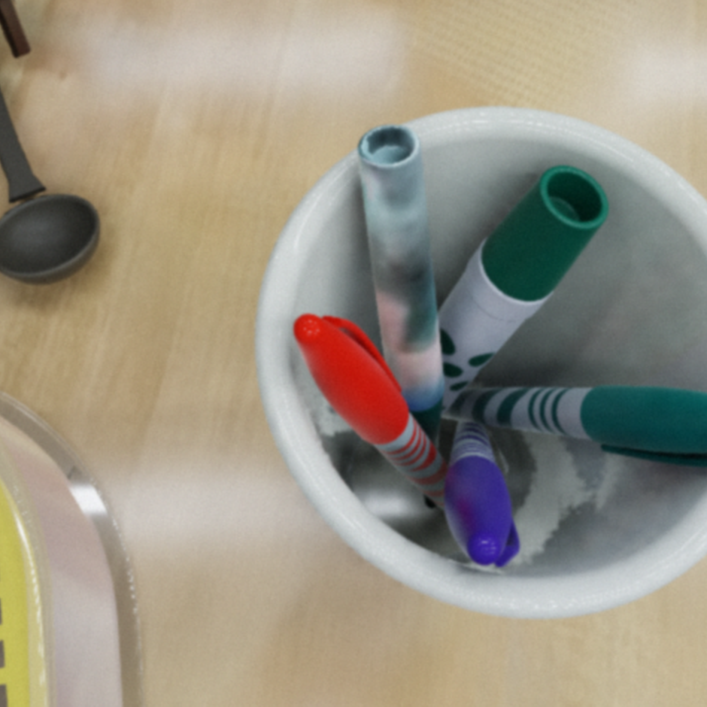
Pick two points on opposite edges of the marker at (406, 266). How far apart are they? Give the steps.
Physical size ≈ 1.2 cm
Opposite edges: (373, 270), (432, 264)
Size in the image = √((432 − 373)² + (270 − 264)²) = 59 px
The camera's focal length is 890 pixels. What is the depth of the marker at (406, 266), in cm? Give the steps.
Depth = focal length × physical size ÷ size in the image = 890 × 1.2 ÷ 59 = 18.1 cm
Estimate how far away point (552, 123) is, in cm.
17.1
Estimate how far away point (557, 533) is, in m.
0.21
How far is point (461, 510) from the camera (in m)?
0.14
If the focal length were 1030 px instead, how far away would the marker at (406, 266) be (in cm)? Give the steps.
Depth = focal length × physical size ÷ size in the image = 1030 × 1.2 ÷ 59 = 20.9 cm
